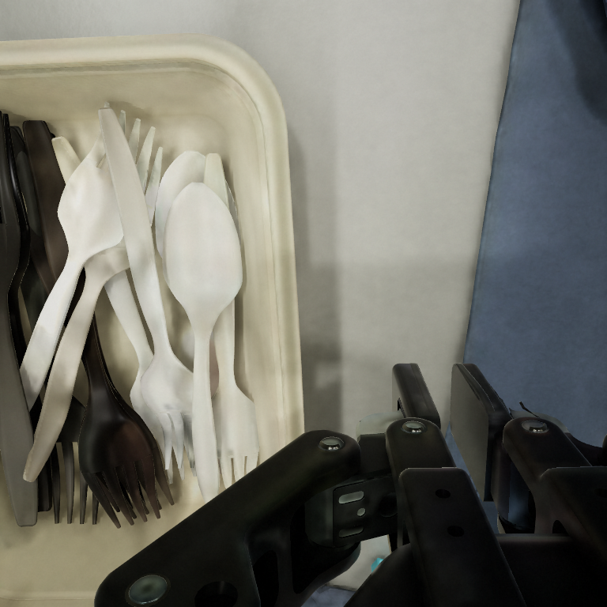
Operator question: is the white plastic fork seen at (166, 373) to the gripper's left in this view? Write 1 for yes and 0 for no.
1
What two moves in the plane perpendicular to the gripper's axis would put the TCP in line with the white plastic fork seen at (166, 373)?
left 3.8 inches; down 0.8 inches
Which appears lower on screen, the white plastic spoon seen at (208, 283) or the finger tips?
the finger tips
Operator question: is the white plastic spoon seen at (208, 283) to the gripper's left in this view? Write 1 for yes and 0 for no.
1
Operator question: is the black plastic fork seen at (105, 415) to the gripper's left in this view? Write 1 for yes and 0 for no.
1
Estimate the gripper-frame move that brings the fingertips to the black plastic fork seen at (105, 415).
left 4.7 inches; down 1.4 inches; forward 2.2 inches
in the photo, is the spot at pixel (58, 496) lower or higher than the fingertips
lower
